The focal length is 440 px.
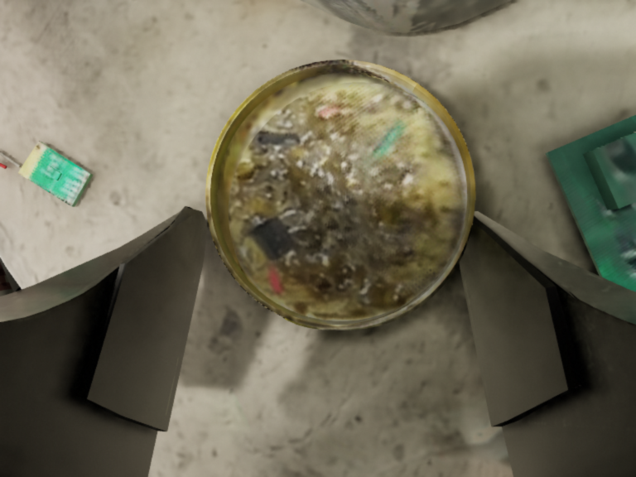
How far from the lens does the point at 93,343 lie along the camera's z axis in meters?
0.088

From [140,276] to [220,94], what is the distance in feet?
0.274

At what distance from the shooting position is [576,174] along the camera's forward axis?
0.144m

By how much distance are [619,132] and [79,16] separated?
193 mm

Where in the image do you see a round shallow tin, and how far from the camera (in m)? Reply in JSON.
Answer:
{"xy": [372, 234], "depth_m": 0.132}

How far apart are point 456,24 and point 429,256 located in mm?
84

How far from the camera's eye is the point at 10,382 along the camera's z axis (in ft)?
0.214

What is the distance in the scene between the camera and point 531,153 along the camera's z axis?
151 mm

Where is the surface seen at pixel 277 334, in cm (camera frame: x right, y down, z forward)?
(-1.5, 3.4, 15.8)

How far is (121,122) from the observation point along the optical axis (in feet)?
0.529

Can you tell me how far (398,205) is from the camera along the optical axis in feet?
0.428

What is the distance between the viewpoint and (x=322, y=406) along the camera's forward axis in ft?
0.514

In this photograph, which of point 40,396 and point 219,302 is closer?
point 40,396

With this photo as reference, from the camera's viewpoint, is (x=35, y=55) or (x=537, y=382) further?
(x=35, y=55)

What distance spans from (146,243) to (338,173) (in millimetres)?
58

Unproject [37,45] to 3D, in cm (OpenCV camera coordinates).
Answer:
(-10.4, -7.2, 16.3)

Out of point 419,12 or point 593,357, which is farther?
point 419,12

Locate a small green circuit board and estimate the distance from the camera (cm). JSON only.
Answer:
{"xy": [65, 182], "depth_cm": 16.0}

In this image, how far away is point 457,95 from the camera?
0.501ft
